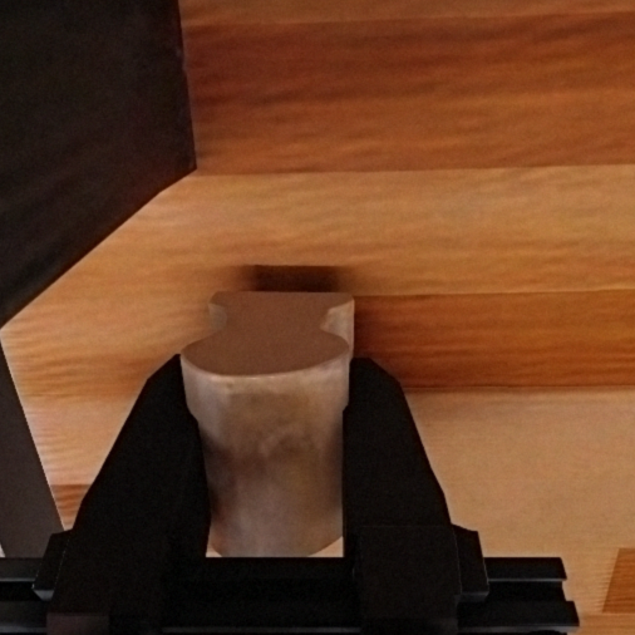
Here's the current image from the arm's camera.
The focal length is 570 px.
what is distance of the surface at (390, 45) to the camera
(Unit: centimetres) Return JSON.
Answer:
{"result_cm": 11.1}
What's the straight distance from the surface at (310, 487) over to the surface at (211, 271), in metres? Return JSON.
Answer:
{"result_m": 0.056}
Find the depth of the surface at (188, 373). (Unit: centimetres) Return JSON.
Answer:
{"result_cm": 10.2}
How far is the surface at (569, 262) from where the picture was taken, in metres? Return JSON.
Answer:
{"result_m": 0.132}
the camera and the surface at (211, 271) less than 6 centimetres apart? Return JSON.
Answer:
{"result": false}
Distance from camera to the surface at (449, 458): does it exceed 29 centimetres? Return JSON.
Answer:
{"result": false}
